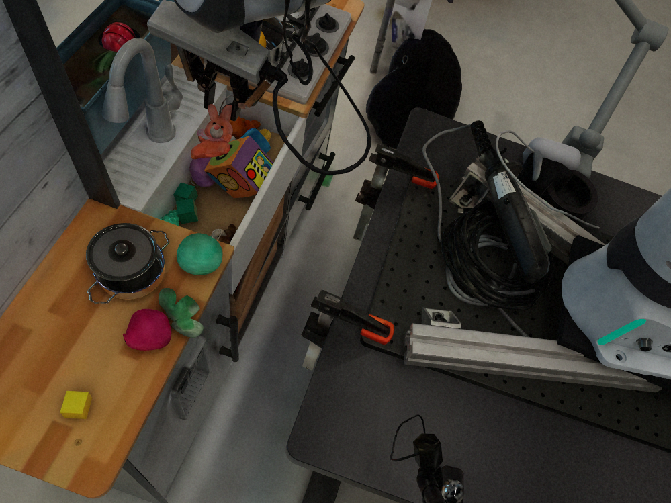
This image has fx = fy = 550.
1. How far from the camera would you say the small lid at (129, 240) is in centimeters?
84.3 cm or so.
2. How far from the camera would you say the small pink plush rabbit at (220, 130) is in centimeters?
78.9 cm or so.
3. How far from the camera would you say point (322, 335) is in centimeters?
74.8 cm or so.
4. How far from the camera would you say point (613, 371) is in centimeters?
67.4 cm or so.
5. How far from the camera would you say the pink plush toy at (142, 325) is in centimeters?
76.9 cm or so.
